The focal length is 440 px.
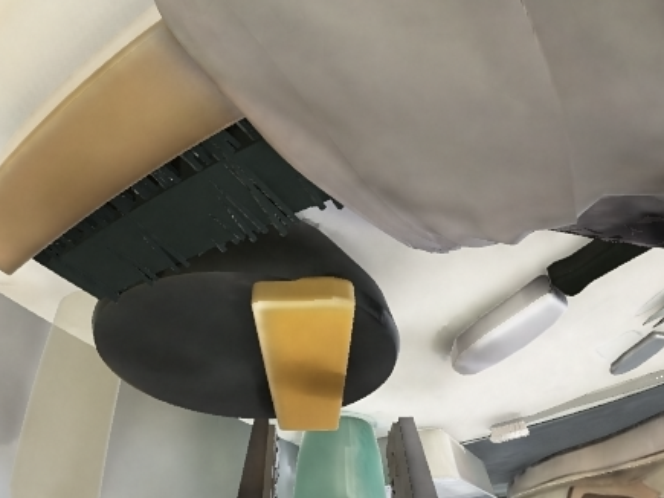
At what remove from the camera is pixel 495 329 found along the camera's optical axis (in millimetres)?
169

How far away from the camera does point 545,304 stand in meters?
0.154

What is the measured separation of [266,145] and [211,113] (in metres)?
0.012

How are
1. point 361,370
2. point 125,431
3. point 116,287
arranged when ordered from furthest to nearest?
1. point 125,431
2. point 361,370
3. point 116,287

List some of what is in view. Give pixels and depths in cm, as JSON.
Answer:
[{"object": "yellow-orange block", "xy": [302, 324], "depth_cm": 10.0}, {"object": "translucent spray bottle", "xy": [61, 455], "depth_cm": 11.5}, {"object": "small grey cap", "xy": [643, 352], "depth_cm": 20.7}]

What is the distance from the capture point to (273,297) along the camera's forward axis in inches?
3.73

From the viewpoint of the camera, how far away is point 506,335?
0.560 feet

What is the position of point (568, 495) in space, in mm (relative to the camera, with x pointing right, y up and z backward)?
(247, -238, -345)

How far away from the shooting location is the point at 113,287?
0.094 meters

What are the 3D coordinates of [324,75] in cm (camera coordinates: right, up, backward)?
(0.0, 1.4, -3.4)

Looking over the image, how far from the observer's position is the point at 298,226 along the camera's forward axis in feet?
0.394

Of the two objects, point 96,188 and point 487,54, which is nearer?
point 487,54

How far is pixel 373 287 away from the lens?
11.6 centimetres

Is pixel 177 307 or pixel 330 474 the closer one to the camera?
pixel 177 307

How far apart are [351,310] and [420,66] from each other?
73mm

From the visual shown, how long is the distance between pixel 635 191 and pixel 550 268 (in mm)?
133

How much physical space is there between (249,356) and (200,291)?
0.109ft

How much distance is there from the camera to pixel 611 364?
223mm
